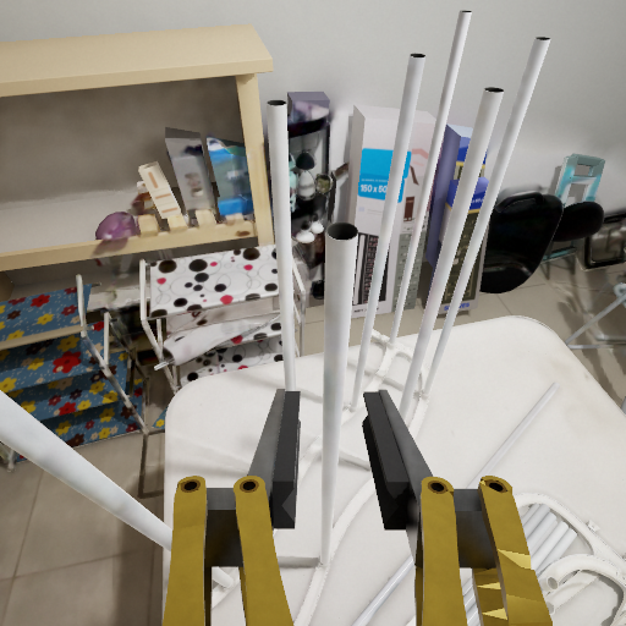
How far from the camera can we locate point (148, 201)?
4.244 feet

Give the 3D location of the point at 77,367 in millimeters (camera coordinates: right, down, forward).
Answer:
(-688, 159, 1164)

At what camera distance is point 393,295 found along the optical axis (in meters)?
1.760

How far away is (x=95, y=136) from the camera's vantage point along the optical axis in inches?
50.19

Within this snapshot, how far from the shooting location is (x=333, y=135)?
4.838ft

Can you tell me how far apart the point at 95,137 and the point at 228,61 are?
2.015 feet

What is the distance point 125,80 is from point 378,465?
1041 millimetres

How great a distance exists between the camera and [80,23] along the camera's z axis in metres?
1.083

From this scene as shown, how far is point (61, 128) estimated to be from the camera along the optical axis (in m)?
1.237

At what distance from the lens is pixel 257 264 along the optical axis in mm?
1202

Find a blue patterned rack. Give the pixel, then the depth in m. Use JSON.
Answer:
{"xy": [75, 363], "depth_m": 1.173}

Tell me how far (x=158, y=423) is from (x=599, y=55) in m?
2.153

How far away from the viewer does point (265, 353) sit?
55.85 inches

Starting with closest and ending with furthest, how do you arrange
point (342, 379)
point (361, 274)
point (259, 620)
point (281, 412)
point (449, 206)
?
point (259, 620)
point (281, 412)
point (342, 379)
point (449, 206)
point (361, 274)

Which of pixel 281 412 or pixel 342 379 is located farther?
pixel 342 379

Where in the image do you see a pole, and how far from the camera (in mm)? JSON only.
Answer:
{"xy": [340, 307], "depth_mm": 163}

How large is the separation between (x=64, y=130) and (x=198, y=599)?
1514 mm

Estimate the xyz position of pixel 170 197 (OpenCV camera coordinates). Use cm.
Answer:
(-42.3, -34.3, 118.2)

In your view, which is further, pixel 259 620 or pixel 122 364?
pixel 122 364
